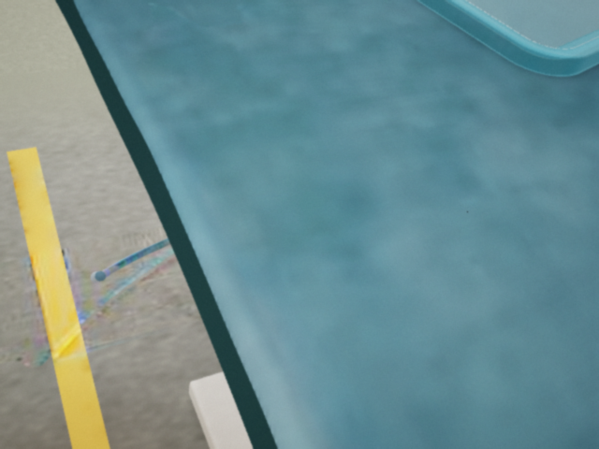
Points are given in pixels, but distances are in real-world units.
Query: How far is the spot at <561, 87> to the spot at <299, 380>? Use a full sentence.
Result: The spot at <561, 87> and the spot at <299, 380> are 178 mm apart.
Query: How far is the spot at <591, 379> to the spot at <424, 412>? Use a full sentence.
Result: The spot at <591, 379> and the spot at <424, 412> are 48 mm apart.
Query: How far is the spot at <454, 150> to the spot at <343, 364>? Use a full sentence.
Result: The spot at <454, 150> and the spot at <343, 364> are 98 mm apart.
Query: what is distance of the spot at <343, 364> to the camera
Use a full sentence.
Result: Looking through the camera, the spot at <343, 364> is about 163 mm away.
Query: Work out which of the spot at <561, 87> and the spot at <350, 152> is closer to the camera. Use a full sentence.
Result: Between the spot at <350, 152> and the spot at <561, 87>, the nearer to the camera turns out to be the spot at <350, 152>.
